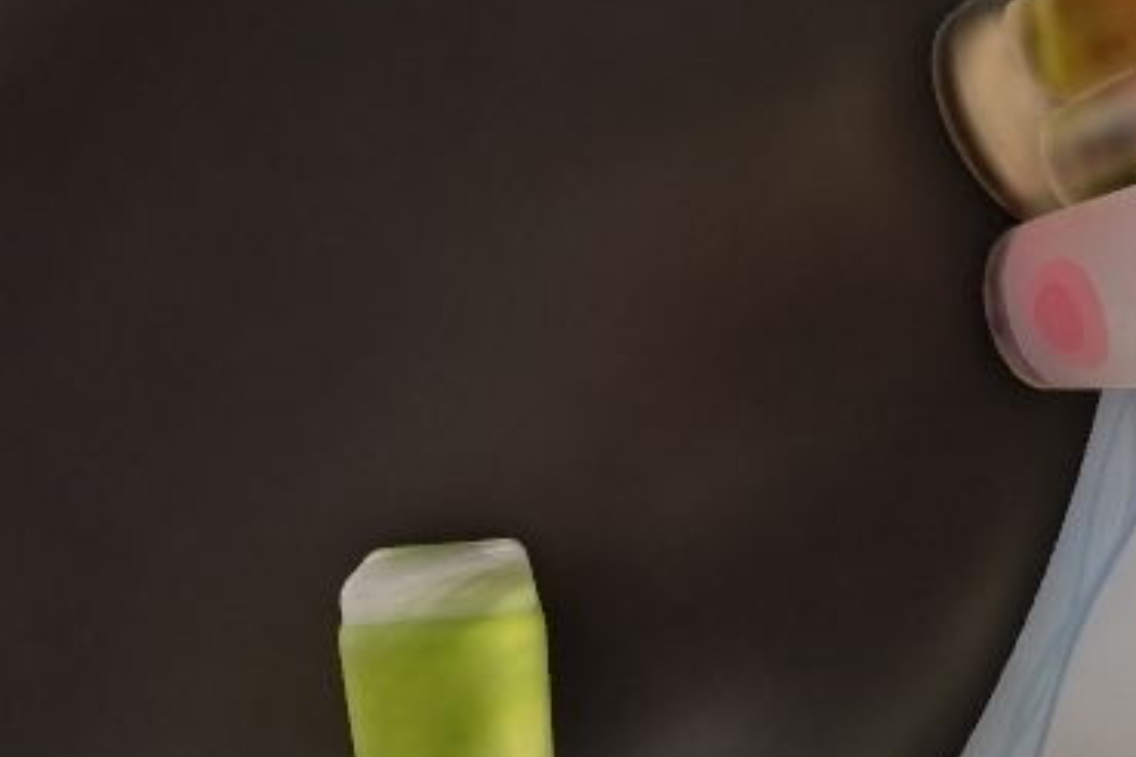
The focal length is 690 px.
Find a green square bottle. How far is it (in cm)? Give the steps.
Pixel: (441, 653)
Endpoints: (345, 684), (547, 669)
Apparent size = sqrt((547 - 345)**2 + (684 - 669)**2) = 203 px
Real size ~ 5.2 cm
Depth = focal length * real size / apparent size = 690 * 5.2 / 203 = 17.7 cm
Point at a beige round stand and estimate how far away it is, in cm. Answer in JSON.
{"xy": [965, 84], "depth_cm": 18.8}
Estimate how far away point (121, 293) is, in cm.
21.0
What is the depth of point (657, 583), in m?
0.217
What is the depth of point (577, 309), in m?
0.212
